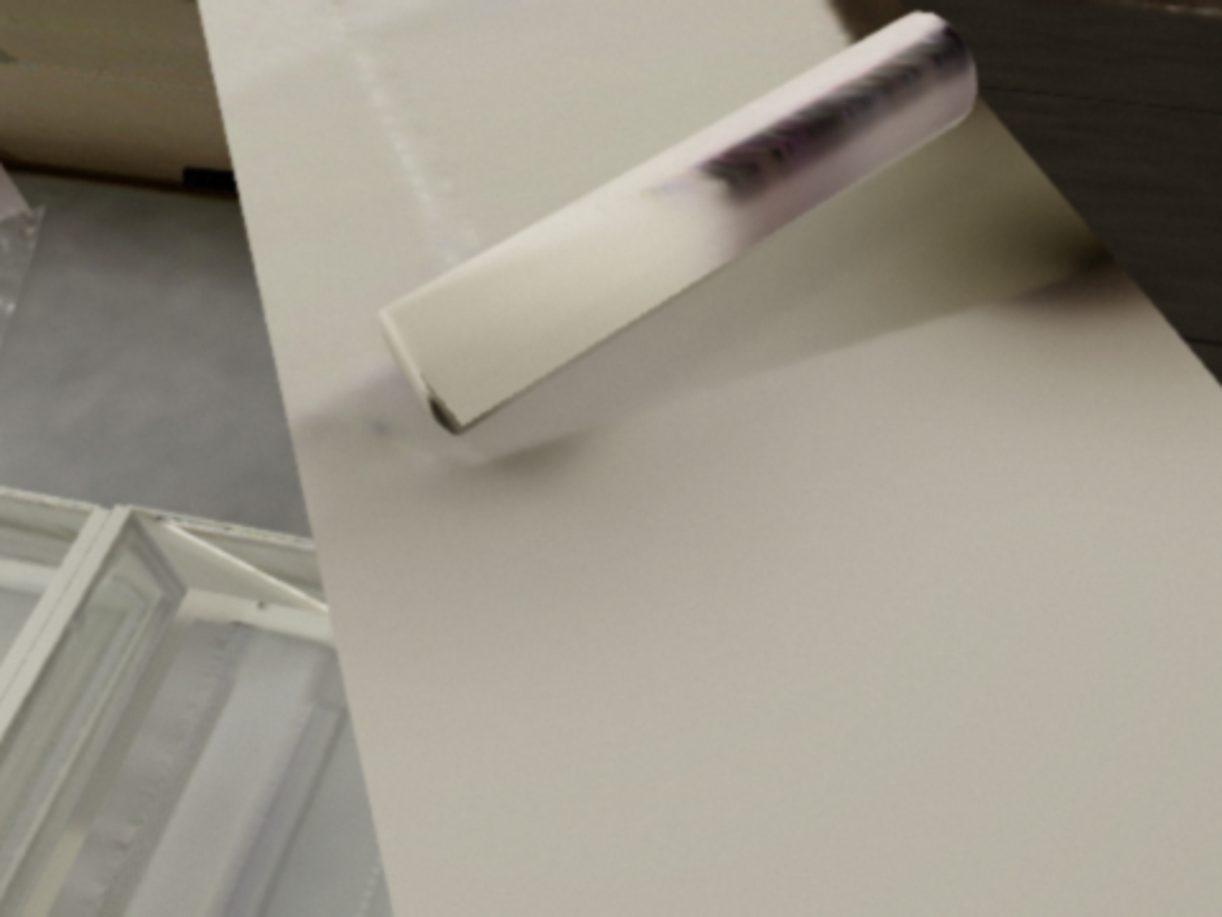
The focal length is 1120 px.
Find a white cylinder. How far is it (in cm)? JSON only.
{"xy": [571, 271], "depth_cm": 39.3}
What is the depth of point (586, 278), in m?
0.395
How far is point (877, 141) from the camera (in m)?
0.451
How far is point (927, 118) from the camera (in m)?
0.464
